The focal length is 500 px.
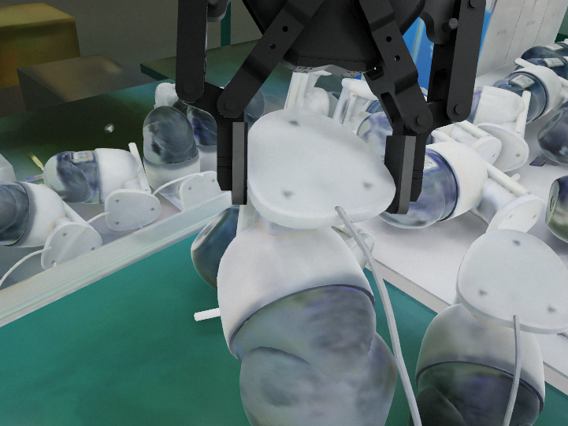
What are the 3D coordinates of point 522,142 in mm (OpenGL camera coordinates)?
(307, 91, -641)

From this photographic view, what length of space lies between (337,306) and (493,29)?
3.143 feet

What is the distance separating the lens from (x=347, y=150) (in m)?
0.250

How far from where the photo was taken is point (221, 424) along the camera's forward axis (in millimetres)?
377

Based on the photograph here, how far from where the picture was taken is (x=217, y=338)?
1.457 feet

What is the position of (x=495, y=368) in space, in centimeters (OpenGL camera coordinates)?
(13.9, -10.3, -33.0)

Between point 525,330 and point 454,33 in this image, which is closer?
point 454,33

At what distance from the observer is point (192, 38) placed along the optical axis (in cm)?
21.0

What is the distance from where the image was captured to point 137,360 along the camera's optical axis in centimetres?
41.9

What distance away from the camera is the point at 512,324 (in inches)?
11.78

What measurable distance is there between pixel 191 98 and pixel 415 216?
0.351 m

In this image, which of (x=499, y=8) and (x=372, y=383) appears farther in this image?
(x=499, y=8)

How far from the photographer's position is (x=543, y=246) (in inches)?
13.32

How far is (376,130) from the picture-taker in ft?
2.029

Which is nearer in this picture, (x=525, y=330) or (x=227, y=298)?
(x=227, y=298)

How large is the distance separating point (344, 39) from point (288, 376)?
15.5 centimetres

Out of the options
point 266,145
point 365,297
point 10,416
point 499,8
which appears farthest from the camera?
point 499,8

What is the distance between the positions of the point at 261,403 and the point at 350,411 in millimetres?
41

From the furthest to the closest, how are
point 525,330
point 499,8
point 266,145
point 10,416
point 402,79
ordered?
point 499,8 → point 10,416 → point 525,330 → point 266,145 → point 402,79

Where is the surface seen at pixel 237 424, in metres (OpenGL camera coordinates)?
(-0.035, -0.161, -0.378)

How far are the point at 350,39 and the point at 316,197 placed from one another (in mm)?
72

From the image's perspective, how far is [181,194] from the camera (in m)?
0.719

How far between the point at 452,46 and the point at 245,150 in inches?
4.20
